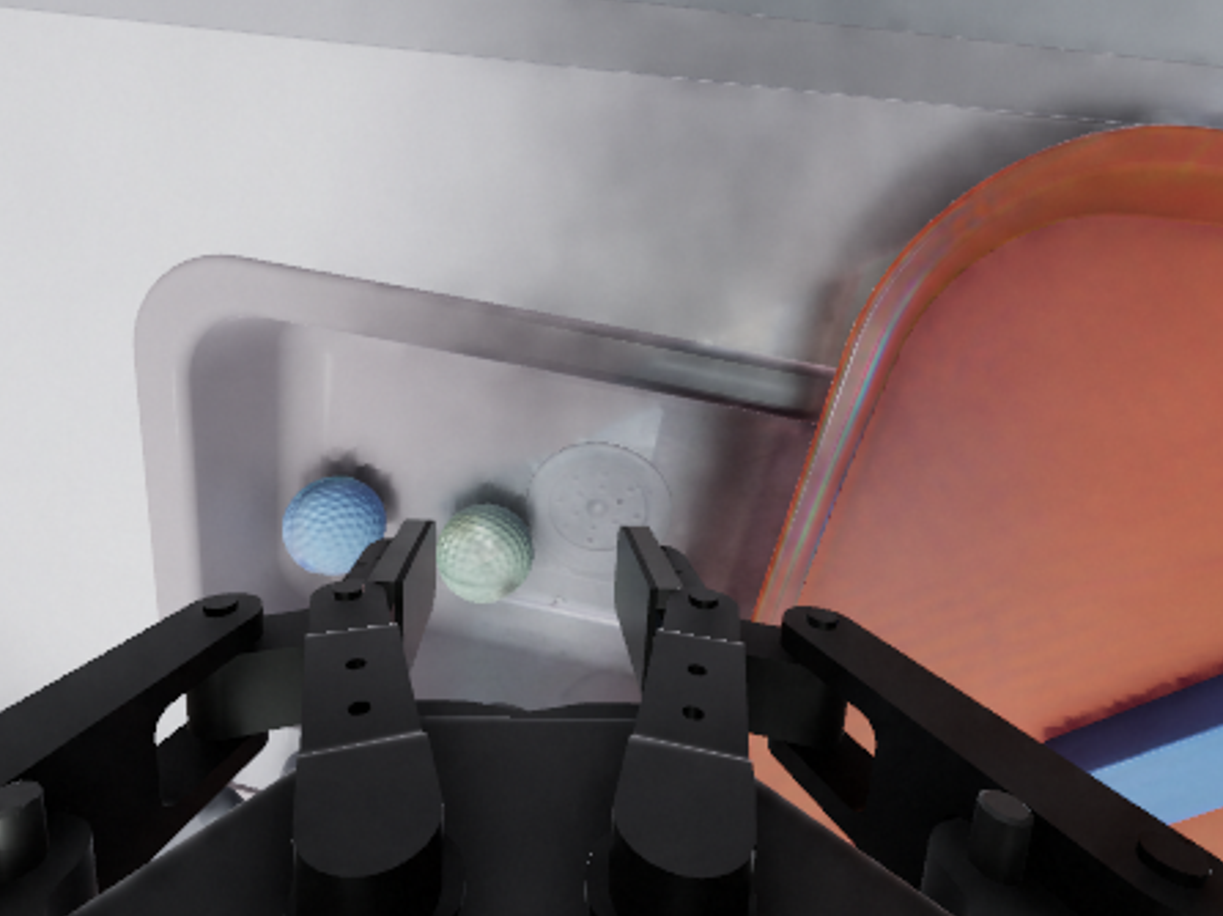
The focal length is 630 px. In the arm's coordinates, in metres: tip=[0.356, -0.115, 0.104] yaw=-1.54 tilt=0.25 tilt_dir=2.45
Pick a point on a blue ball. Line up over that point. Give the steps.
Blue ball: pixel (313, 519)
Where the gripper would land: (576, 408)
Error right in the picture ≈ -0.096 m
Error up in the picture ≈ -0.042 m
Picture right, in the arm's axes = (cos(yaw), sin(yaw)) = (cos(-1.54), sin(-1.54)) = (0.031, -1.000)
Picture up, in the arm's axes = (-sin(yaw), cos(yaw)) = (1.000, 0.031)
Move = error right · picture right + error up · picture up = -0.096 · (0.031, -1.000) + (-0.042) · (1.000, 0.031) = (-0.045, 0.095) m
New position = tip + move = (0.356, -0.115) + (-0.045, 0.095) = (0.311, -0.020) m
Length of the move = √((-0.045)² + 0.095²) = 0.105 m
Already lined up (within 0.02 m)? 0.105 ≥ 0.02, so no
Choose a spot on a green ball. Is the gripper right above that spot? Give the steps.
Green ball: pixel (483, 571)
Where the gripper would land: (576, 408)
Error right in the picture ≈ -0.029 m
Error up in the picture ≈ -0.055 m
Picture right, in the arm's axes = (cos(yaw), sin(yaw)) = (cos(-1.54), sin(-1.54)) = (0.031, -1.000)
Picture up, in the arm's axes = (-sin(yaw), cos(yaw)) = (1.000, 0.031)
Move = error right · picture right + error up · picture up = -0.029 · (0.031, -1.000) + (-0.055) · (1.000, 0.031) = (-0.056, 0.027) m
New position = tip + move = (0.356, -0.115) + (-0.056, 0.027) = (0.300, -0.088) m
Length of the move = √((-0.056)² + 0.027²) = 0.062 m
Lined up (within 0.02 m)? 0.062 ≥ 0.02, so no
